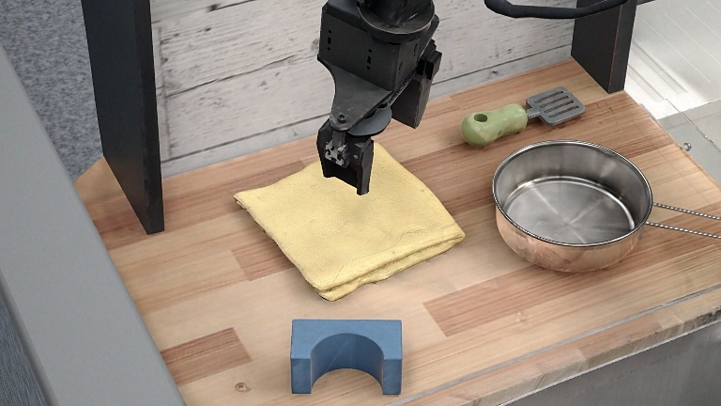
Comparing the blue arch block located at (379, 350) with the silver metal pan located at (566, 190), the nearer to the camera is the blue arch block.
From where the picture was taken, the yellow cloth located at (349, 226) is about 93.3 centimetres away.
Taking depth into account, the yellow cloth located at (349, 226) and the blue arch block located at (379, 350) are 12.3 centimetres apart.
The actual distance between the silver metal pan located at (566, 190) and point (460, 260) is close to 9.5 centimetres.
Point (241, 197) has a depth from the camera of 95.3 centimetres.
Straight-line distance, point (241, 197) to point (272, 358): 13.0 centimetres.
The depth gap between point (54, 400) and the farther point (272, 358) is 33.2 centimetres.
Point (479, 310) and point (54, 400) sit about 40.2 centimetres from each other.
